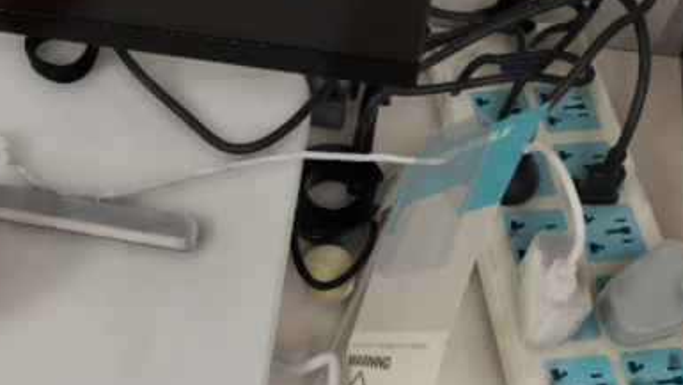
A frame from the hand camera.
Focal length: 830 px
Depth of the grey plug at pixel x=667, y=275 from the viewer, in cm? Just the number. 43.1
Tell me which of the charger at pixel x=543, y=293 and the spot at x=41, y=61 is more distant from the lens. spot at x=41, y=61
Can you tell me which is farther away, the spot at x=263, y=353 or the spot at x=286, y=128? spot at x=286, y=128
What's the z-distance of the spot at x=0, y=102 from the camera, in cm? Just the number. 46.4
